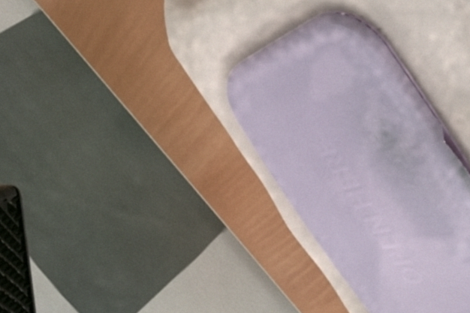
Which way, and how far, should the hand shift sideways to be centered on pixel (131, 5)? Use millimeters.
Left: 78 mm.
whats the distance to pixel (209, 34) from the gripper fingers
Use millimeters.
133 mm.
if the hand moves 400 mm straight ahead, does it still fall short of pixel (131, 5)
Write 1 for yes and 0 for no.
0
